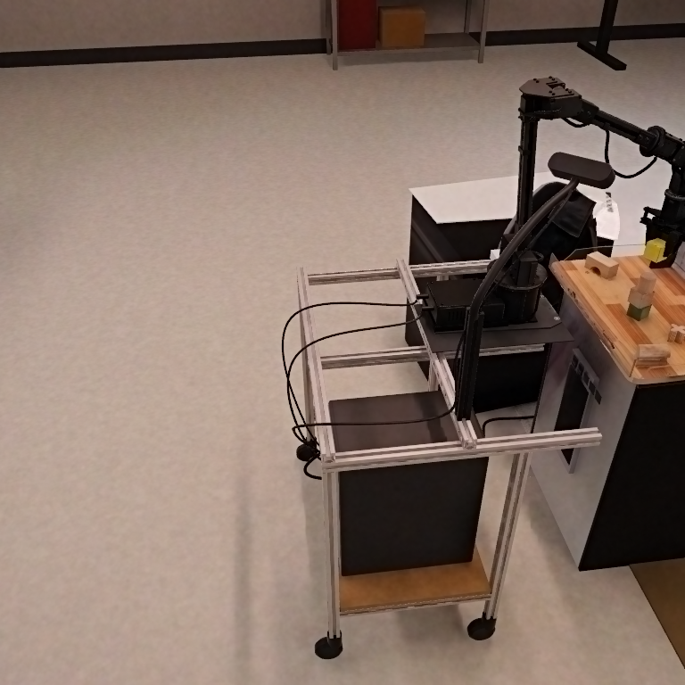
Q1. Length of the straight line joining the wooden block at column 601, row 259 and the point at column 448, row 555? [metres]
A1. The real-world distance between the wooden block at column 601, row 259 and the point at column 448, row 555 is approximately 0.67 meters.

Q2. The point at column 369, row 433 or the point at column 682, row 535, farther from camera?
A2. When the point at column 369, row 433 and the point at column 682, row 535 are compared by camera distance, the farther is the point at column 682, row 535.

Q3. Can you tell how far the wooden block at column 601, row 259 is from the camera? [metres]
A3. The distance from the camera to the wooden block at column 601, row 259 is 1.41 meters.

